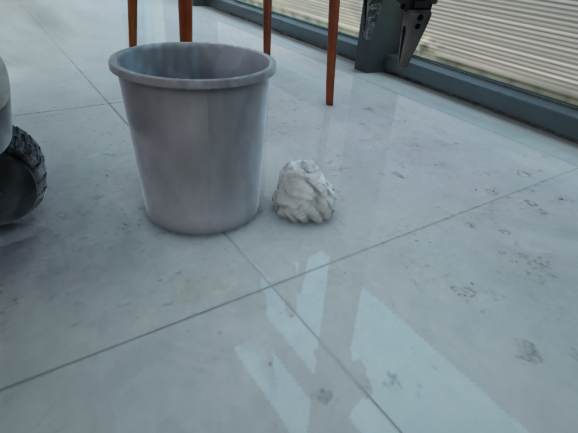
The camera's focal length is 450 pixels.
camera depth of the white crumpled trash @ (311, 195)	69.3 cm
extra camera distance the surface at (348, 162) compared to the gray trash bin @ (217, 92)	37.3 cm
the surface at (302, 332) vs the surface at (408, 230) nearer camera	the surface at (302, 332)
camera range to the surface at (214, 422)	42.6 cm
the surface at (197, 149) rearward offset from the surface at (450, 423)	15.4 cm
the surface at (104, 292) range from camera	56.5 cm
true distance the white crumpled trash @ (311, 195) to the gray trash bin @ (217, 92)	22.1 cm
